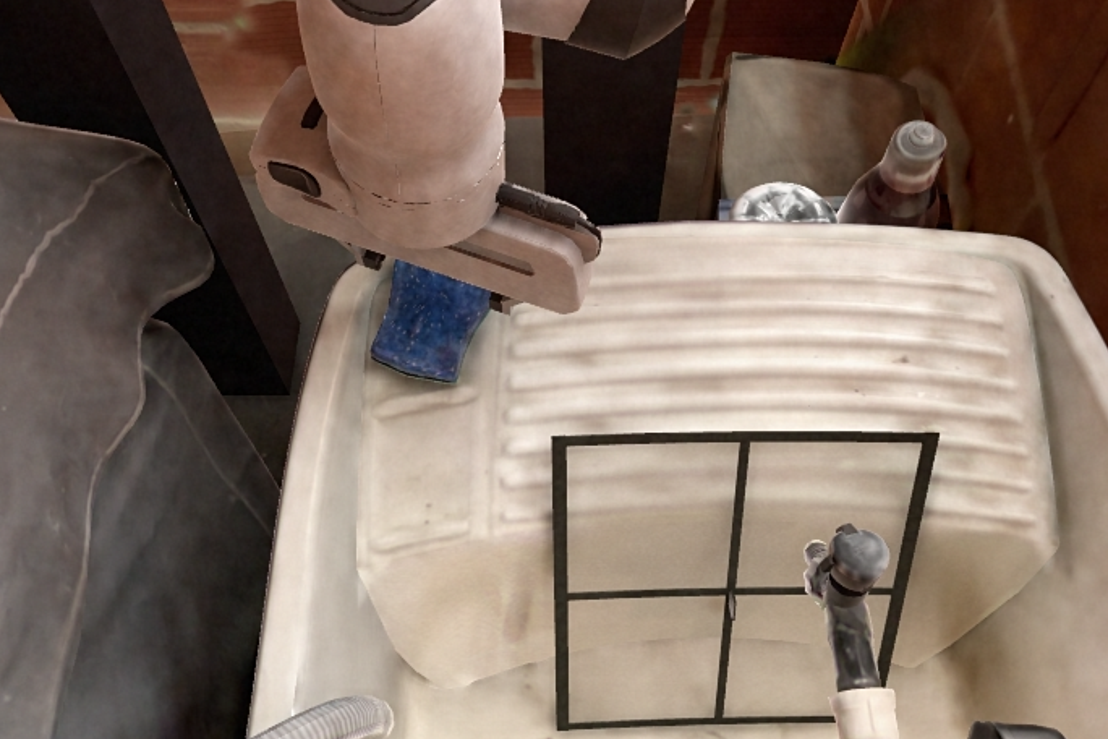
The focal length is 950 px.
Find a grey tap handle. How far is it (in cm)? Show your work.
Location: (857, 568)
Opposite edges: (829, 545), (884, 572)
Size in the image = √((884 − 829)² + (572 − 545)²) = 61 px
Actual size ≈ 2.5 cm
Distance from the camera = focal length × actual size / size in the image = 950 × 2.5 / 61 = 38.9 cm
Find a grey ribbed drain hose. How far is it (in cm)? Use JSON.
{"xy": [345, 721], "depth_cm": 49.0}
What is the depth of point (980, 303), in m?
0.688
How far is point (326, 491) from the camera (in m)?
0.590
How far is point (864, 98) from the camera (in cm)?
131.6
